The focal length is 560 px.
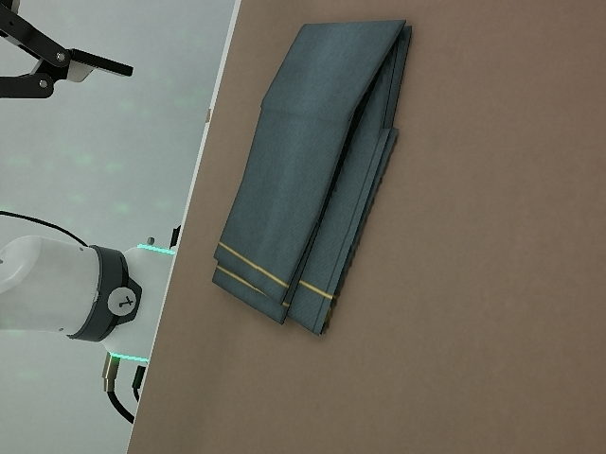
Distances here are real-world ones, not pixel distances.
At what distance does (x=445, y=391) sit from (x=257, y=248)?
0.210m

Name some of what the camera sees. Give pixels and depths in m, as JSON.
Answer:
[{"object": "denim trousers", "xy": [356, 93], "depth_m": 0.419}]

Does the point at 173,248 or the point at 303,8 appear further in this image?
the point at 173,248

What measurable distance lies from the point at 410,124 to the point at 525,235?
0.416ft

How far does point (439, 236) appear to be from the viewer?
358mm

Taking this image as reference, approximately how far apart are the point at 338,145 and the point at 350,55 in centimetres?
7.8

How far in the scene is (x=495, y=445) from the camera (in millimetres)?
297

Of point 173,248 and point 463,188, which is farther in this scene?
point 173,248

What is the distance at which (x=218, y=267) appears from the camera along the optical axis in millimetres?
530

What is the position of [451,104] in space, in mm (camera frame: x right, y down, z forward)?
(99, -82, 377)

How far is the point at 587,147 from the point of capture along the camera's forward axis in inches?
11.74

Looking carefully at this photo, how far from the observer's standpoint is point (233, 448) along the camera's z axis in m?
0.468

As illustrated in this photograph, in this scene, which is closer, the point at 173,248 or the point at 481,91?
the point at 481,91

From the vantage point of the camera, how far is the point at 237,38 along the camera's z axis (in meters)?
0.647

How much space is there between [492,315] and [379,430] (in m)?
0.107

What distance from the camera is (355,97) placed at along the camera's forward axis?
1.369 feet

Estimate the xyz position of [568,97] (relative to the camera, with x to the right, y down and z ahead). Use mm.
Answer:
(148, -72, 313)

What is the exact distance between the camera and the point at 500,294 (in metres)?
0.316
